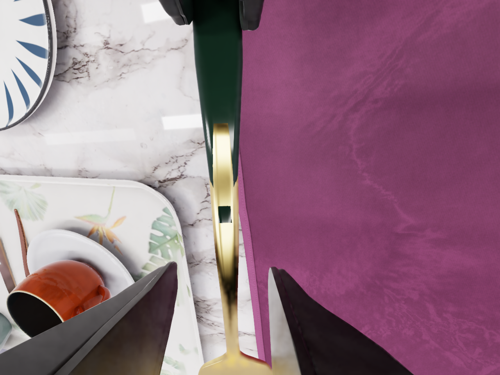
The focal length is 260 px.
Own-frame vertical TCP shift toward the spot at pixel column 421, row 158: Up.
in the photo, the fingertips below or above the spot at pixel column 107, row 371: Above.
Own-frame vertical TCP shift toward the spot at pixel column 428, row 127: Up.
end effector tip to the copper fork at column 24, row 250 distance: 0.36 metres.
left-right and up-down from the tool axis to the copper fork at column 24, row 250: 0.27 metres left, then 0.04 metres down.
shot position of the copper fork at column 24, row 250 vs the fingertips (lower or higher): Higher.
